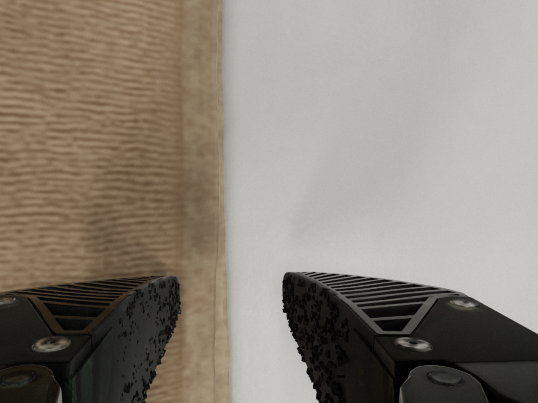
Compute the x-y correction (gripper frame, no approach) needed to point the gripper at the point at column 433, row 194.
right 0.078 m, up 0.027 m
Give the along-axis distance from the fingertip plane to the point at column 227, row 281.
0.010 m
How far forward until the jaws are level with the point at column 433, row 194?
0.046 m
